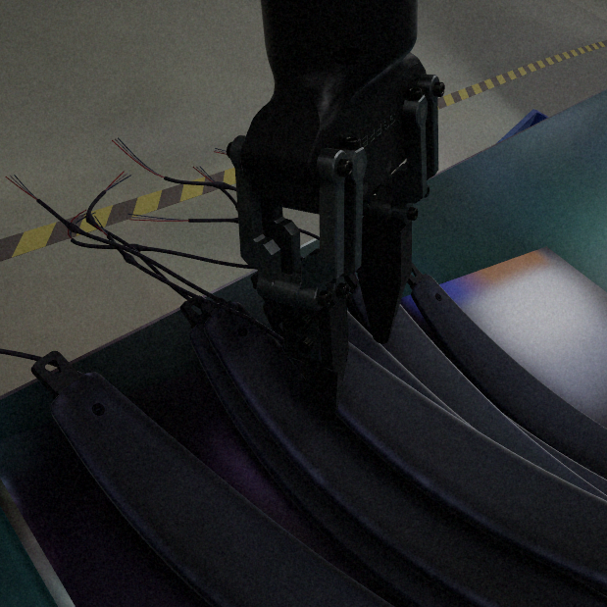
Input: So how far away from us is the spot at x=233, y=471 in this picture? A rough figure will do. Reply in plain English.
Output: Roughly 12 in.
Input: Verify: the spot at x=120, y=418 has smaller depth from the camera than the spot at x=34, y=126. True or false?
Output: True
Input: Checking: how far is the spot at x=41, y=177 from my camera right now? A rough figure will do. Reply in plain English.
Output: I'd say 66 in.
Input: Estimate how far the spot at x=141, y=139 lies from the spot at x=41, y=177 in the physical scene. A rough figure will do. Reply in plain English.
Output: It's about 14 in.
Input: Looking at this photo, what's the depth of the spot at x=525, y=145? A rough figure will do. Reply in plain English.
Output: I'd estimate 29 in.
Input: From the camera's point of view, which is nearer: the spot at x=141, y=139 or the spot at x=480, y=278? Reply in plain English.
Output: The spot at x=480, y=278 is closest.
